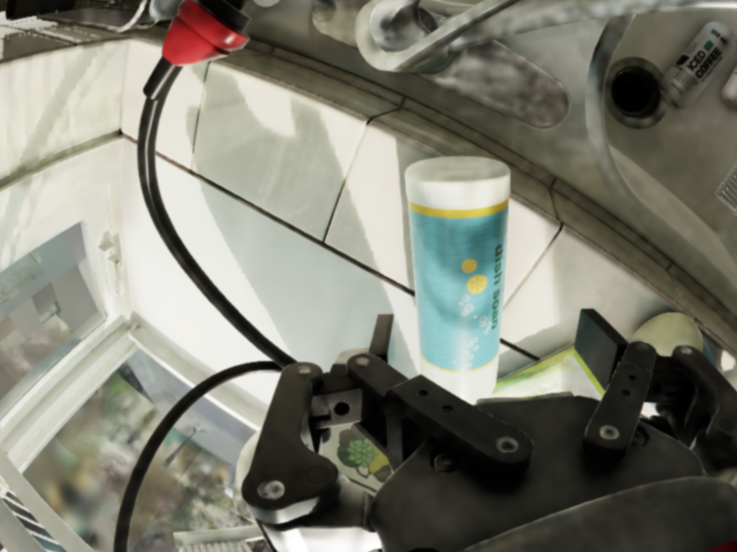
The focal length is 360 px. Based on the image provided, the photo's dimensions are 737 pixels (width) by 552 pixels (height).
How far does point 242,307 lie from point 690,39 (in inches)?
28.84

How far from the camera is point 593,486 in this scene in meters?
0.058

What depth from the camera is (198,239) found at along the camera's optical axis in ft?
1.169

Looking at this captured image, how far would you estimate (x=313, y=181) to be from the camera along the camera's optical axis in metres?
0.274

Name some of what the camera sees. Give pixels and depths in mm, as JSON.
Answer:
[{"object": "blue white bottle", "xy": [448, 240], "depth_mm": 192}]

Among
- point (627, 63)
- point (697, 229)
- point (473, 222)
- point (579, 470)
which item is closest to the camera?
point (579, 470)

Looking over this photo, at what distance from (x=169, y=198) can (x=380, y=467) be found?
0.342m

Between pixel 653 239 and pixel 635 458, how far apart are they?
1.006ft

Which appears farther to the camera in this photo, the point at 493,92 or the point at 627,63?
the point at 627,63

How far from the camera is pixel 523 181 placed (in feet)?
0.868

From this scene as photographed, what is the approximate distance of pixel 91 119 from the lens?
0.276 m

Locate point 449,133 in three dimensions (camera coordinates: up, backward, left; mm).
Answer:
(124, -291, -68)

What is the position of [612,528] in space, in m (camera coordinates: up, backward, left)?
(-0.031, -0.029, -0.029)

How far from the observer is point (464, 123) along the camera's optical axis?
0.294 m

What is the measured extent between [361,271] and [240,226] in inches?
4.91

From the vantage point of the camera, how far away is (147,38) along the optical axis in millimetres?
267

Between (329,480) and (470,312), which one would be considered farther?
(470,312)

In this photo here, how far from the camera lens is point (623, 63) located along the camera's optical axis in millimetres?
375
